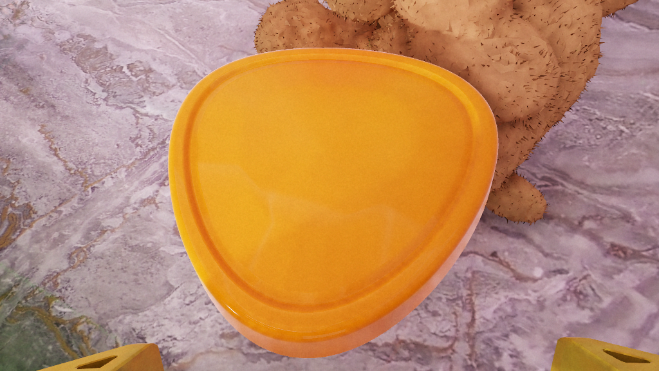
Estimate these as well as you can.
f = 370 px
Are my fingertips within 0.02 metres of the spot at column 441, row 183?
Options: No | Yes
No
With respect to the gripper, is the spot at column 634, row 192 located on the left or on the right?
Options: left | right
right
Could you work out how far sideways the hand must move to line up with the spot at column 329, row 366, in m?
left by 0.007 metres
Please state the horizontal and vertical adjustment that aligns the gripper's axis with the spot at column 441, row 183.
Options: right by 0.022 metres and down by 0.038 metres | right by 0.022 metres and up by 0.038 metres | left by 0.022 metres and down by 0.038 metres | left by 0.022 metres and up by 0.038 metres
right by 0.022 metres and up by 0.038 metres
